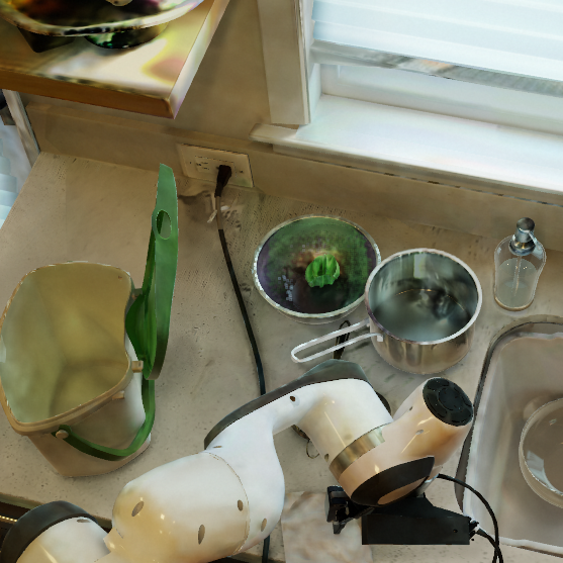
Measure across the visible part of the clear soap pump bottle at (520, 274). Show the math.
True size ≈ 6.5 cm
Opposite edges: (495, 269), (537, 278)
Apparent size = sqrt((537 - 495)^2 + (278 - 269)^2) = 43 px
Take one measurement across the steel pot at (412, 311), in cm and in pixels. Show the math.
True size ≈ 15.8 cm
Opposite edges: (383, 358), (393, 253)
Apparent size = sqrt((393 - 383)^2 + (358 - 253)^2) = 105 px
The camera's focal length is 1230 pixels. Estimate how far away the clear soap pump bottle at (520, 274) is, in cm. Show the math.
Depth = focal length * true size / apparent size = 1230 * 6.5 / 43 = 185.9 cm
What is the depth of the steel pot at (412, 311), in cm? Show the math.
Depth = focal length * true size / apparent size = 1230 * 15.8 / 105 = 185.1 cm
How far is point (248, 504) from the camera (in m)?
1.228
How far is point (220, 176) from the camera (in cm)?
200.3
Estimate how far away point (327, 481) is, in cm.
177.9
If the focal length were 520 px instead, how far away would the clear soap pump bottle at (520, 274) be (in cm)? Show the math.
Depth = focal length * true size / apparent size = 520 * 6.5 / 43 = 78.6 cm
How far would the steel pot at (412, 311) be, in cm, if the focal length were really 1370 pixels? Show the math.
Depth = focal length * true size / apparent size = 1370 * 15.8 / 105 = 206.2 cm
